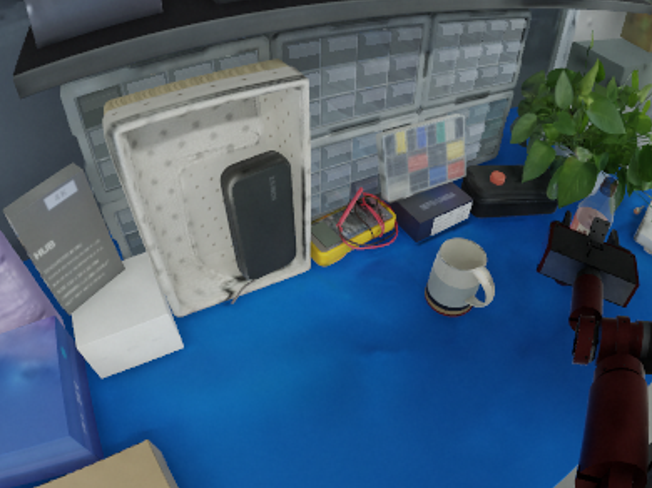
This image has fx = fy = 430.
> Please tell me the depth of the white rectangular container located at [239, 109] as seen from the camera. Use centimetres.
About 57.0 centimeters
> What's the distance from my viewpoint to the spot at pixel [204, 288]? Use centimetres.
About 69.5 centimeters
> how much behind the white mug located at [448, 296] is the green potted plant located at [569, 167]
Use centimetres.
About 9.8 centimeters
